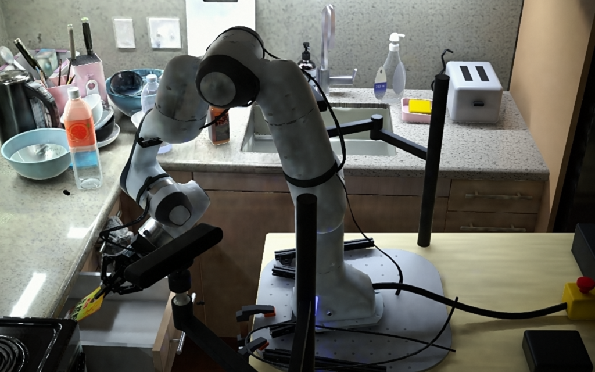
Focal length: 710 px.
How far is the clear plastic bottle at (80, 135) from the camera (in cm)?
215.3
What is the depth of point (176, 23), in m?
2.62
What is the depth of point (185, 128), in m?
1.44
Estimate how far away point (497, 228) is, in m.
2.27
